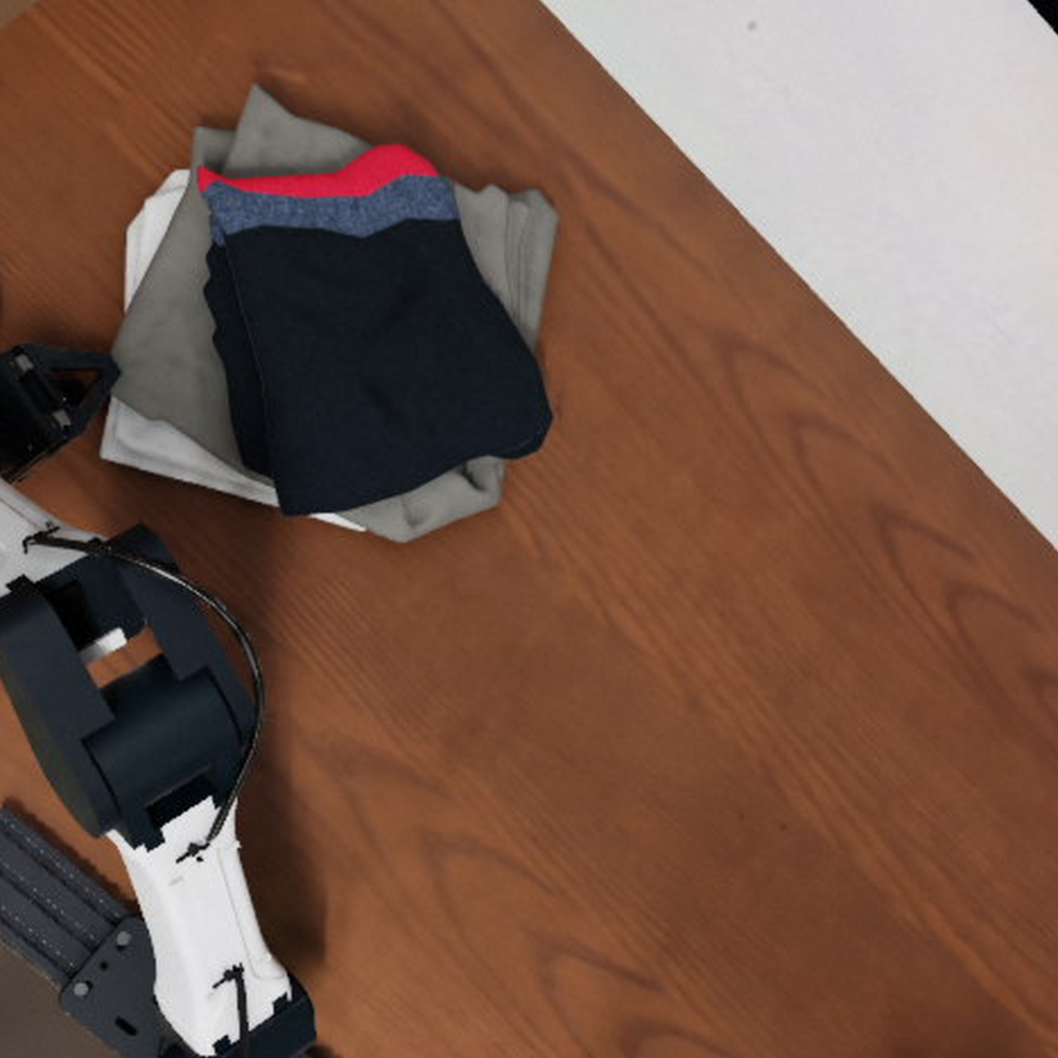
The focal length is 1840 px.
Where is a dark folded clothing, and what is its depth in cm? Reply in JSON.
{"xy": [360, 362], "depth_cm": 124.9}
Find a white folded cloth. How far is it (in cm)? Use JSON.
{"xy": [161, 439], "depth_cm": 125.3}
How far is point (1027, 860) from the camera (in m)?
1.553
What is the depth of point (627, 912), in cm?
136.7
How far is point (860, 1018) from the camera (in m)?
1.444
